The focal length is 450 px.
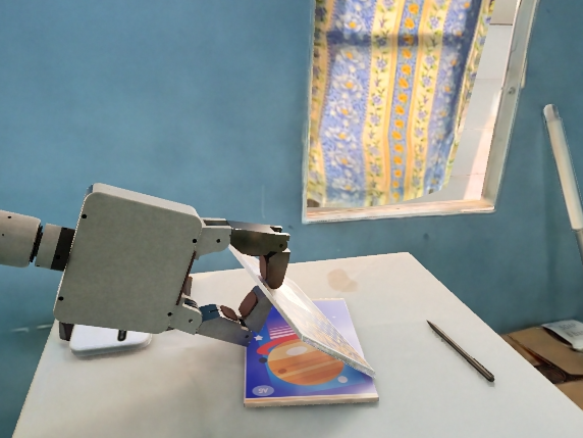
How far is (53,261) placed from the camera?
0.463 meters

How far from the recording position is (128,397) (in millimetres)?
549

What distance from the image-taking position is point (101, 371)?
0.591 metres

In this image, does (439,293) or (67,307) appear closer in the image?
(67,307)

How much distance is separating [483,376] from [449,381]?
1.85 inches

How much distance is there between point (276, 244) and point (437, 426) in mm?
280

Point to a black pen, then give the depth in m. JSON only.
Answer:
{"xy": [441, 334], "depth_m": 0.671}

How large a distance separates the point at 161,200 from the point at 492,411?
466 millimetres

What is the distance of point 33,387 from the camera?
56.1cm

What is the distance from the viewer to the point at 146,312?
0.522m

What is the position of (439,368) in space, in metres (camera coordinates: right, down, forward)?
(0.201, 0.202, 0.613)

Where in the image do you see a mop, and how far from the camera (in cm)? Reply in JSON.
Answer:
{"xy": [563, 165], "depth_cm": 119.1}

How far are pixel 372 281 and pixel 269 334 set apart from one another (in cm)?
25.3

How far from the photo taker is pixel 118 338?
63.3 centimetres

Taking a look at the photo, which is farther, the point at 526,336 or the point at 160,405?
the point at 526,336

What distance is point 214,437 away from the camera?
0.498 m

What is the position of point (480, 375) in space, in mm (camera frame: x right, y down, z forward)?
(251, 207, 602)

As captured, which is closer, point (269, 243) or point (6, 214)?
point (6, 214)

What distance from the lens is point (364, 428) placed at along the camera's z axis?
0.515 meters
